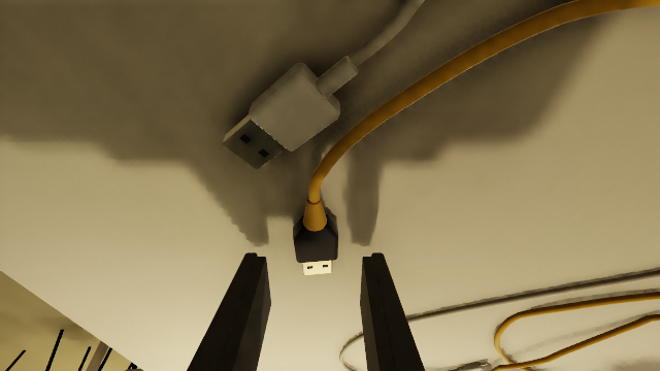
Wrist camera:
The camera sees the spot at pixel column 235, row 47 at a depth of 2.6 inches.
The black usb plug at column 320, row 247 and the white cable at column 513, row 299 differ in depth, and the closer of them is the black usb plug.
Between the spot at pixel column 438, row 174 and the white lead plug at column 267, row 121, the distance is 2.2 inches.
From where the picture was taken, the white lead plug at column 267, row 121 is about 2.8 inches away.
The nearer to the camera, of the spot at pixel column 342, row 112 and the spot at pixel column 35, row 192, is the spot at pixel column 342, row 112.
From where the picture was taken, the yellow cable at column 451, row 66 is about 2.4 inches away.
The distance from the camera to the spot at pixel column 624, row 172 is 3.7 inches.
